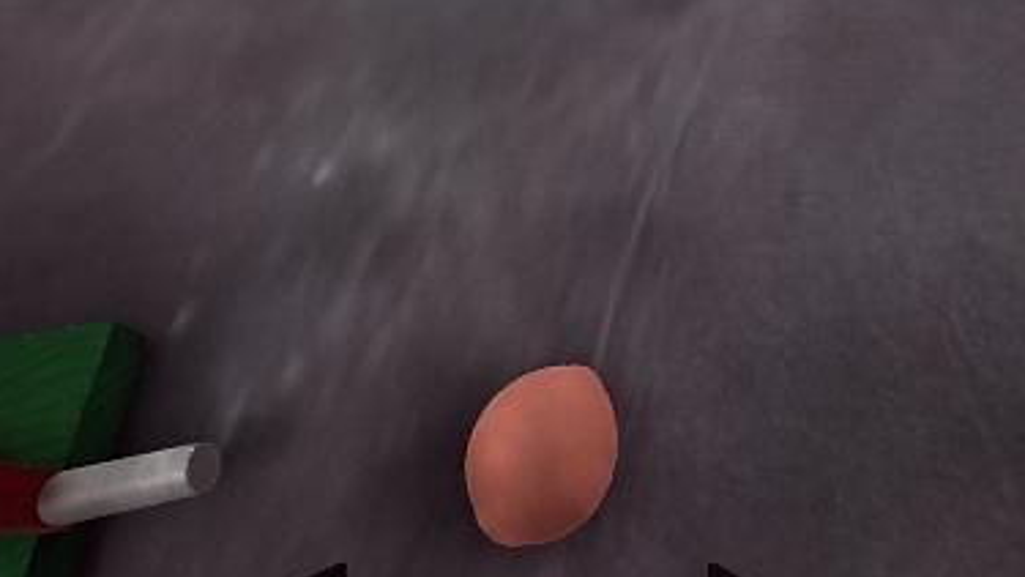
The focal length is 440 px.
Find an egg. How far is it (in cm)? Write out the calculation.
Location: (545, 425)
Edge pixels: (467, 456), (617, 456)
Size in pixels = 617 - 467 = 150 px
Real size ≈ 4.2 cm
Depth = focal length · real size / size in pixels = 440 · 4.2 / 150 = 12.3 cm
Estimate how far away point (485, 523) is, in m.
0.12
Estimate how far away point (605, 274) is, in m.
0.19
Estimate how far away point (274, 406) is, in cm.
16.0
